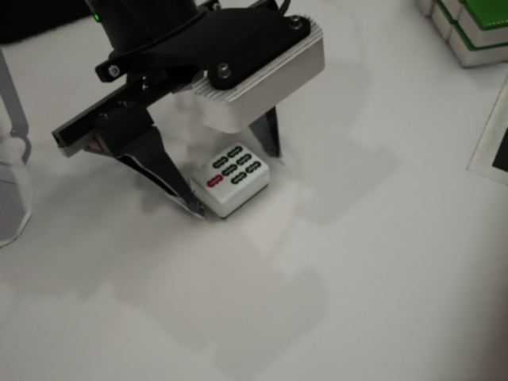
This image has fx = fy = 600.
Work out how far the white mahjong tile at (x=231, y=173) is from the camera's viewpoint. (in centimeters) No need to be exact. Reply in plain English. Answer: The white mahjong tile at (x=231, y=173) sits 40 cm from the camera.
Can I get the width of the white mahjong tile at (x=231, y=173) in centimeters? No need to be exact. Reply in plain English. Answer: The white mahjong tile at (x=231, y=173) has a width of 5 cm.
